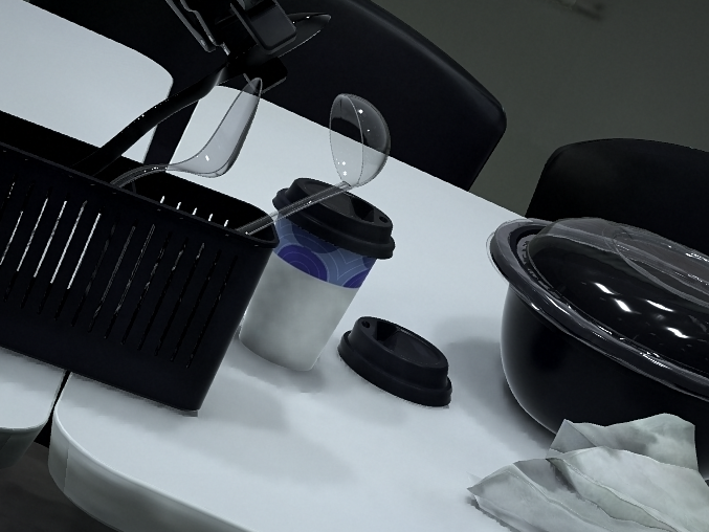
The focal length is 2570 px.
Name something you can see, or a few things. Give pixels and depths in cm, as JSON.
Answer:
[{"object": "black spoon", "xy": [241, 64], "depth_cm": 147.8}, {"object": "small black lid", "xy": [403, 367], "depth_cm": 164.7}, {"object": "black basket", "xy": [174, 329], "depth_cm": 143.4}, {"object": "white tissue", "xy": [655, 499], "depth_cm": 157.2}, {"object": "clear spoon", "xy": [358, 131], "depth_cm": 148.6}]

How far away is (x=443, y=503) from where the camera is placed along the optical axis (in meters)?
1.505

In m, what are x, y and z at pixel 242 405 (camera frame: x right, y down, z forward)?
(-0.066, 0.082, 1.509)

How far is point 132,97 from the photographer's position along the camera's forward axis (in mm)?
2036

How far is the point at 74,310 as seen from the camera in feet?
4.666

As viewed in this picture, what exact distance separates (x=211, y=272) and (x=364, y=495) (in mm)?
157

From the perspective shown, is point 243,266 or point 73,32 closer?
point 243,266

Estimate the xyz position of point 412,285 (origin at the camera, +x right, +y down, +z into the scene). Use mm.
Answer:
(42, 14, 1893)

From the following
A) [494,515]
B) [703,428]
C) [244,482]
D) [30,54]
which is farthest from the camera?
[30,54]

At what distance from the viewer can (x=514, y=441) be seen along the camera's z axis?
166.5 cm

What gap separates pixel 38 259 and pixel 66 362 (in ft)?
0.210

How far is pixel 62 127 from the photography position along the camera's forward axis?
1.876 m

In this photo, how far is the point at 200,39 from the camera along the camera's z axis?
1.518 metres

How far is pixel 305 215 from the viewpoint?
1.567 meters

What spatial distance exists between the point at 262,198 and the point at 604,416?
38.2 cm

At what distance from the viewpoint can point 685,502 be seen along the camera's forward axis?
5.185ft

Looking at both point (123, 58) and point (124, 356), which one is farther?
point (123, 58)

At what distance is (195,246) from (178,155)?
530 millimetres
